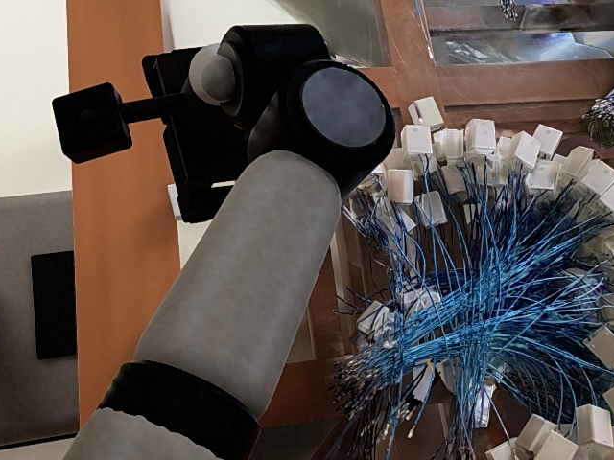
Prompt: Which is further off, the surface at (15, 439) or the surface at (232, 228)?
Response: The surface at (15, 439).

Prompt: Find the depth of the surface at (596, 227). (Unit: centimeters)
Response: 65.4 cm.

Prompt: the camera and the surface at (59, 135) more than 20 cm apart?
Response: Yes.

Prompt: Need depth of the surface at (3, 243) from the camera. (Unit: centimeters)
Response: 127.0 cm.

